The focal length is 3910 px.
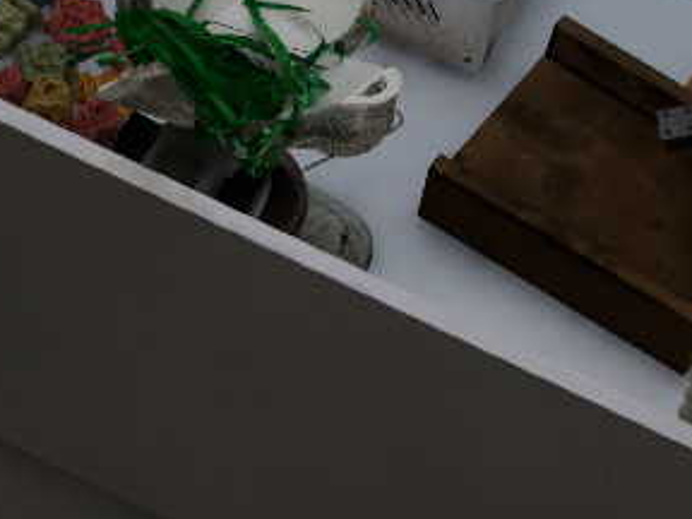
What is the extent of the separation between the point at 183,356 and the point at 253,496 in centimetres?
12.6

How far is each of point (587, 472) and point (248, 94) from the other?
32.3cm

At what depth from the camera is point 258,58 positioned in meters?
2.52

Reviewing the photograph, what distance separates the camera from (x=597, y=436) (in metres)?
2.42

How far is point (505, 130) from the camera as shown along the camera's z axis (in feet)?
9.27

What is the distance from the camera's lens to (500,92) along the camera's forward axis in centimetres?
289.3

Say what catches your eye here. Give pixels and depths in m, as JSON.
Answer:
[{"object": "green bear", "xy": [8, 25], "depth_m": 2.825}]

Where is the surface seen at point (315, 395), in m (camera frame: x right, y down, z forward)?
(-0.019, 0.087, 2.511)

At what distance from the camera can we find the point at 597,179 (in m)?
2.81

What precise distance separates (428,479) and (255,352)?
0.456 feet

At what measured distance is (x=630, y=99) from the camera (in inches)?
112.84

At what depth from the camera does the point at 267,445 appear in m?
2.57

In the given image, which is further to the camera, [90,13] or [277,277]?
[90,13]

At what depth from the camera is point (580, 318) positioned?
109.05 inches

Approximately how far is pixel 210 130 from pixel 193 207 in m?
0.05

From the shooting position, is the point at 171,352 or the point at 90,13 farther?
the point at 90,13

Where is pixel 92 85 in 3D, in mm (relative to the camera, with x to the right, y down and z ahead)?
(-180, -124, 2797)
